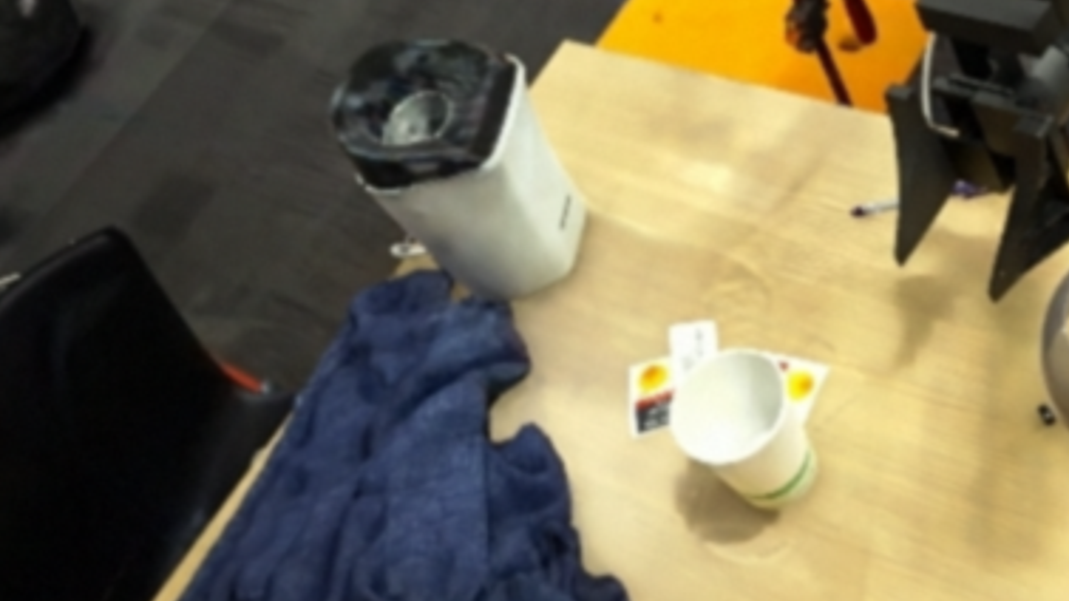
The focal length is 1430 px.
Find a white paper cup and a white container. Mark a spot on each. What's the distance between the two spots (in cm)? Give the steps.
White paper cup: pixel (772, 443), depth ≈ 98.3 cm
White container: pixel (508, 205), depth ≈ 117.9 cm
Gap across the image ≈ 25.9 cm
Depth gap = 117.9 - 98.3 = 19.6 cm
Distance = √(gap across the image² + depth gap²) = √(25.9² + 19.6²) = 32.5 cm
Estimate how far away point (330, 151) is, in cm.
270.7
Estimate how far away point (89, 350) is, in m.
1.538
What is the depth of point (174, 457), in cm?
161.9
